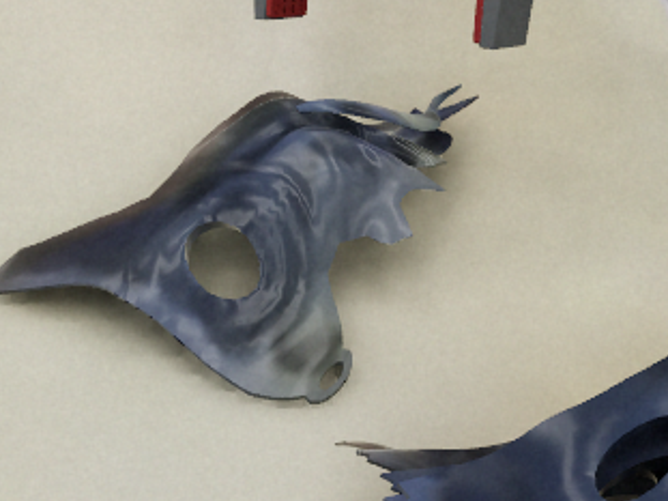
Question: What's the depth to point (527, 117)?
[a] 535mm [b] 290mm
Answer: a

Question: Could you estimate how far point (35, 396) is from the camera?
[a] 273mm [b] 394mm [c] 189mm [d] 570mm
Answer: b

Question: Tell me the distance between point (35, 396) and point (475, 332).
[a] 133mm [b] 74mm
Answer: a

Question: What's the 3D distance point (492, 244) to point (35, 203)?
[a] 152mm [b] 104mm [c] 221mm [d] 323mm
Answer: a

Question: Camera distance of point (35, 203)?
[a] 465mm [b] 261mm [c] 147mm [d] 827mm
Answer: a

Question: the camera and point (492, 244) less than 650mm apart?
[a] No [b] Yes
Answer: b

Question: Depth estimate for point (475, 332), please.
[a] 433mm [b] 233mm
Answer: a

